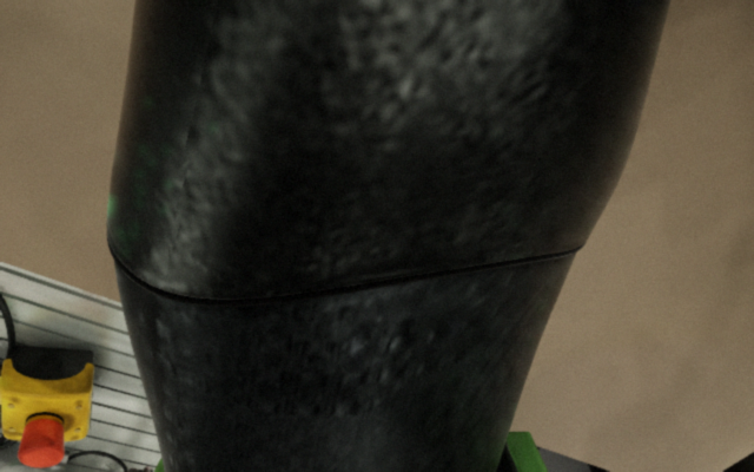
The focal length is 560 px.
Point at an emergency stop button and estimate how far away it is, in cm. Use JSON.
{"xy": [28, 394], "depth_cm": 52.2}
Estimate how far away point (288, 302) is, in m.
0.066
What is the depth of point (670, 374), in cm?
53.8
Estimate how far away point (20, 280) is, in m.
0.515
